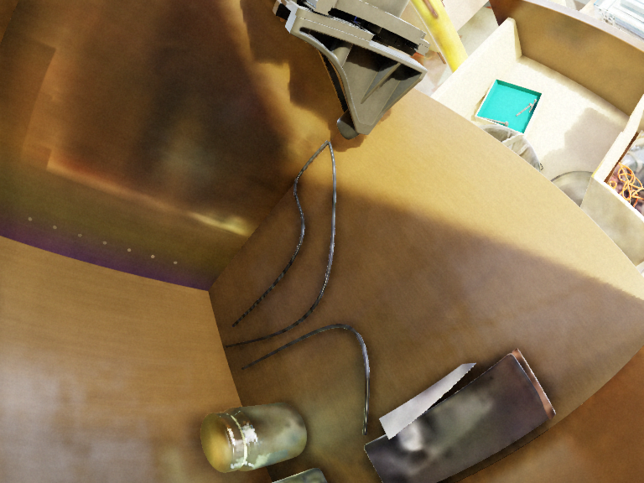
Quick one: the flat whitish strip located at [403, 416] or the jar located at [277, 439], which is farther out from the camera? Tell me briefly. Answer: That's the jar.
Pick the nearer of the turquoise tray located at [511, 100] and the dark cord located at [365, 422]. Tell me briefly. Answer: The closer one is the dark cord.
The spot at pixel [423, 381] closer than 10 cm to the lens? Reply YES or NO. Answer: NO
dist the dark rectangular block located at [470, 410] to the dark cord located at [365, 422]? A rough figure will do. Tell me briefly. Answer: About 9 cm.
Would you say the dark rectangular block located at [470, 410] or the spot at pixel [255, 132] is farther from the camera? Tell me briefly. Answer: Farther: the spot at pixel [255, 132]
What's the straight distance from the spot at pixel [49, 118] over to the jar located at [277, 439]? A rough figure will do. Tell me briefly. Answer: Just about 34 cm.
